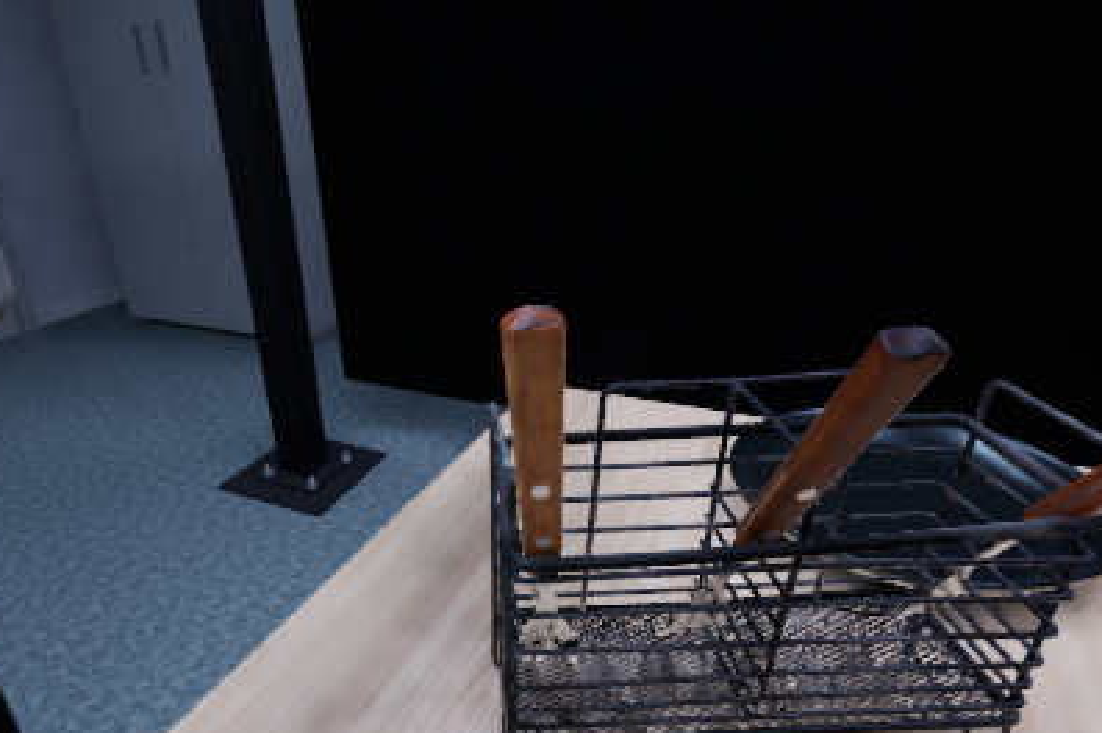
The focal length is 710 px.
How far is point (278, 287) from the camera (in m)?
1.50
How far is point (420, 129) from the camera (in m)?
1.46
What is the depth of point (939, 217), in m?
1.14
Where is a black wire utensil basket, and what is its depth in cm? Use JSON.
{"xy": [972, 534], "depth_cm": 23.5}
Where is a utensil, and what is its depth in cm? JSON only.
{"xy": [539, 392], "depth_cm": 19.3}
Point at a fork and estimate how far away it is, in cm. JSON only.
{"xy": [786, 501], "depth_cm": 22.2}
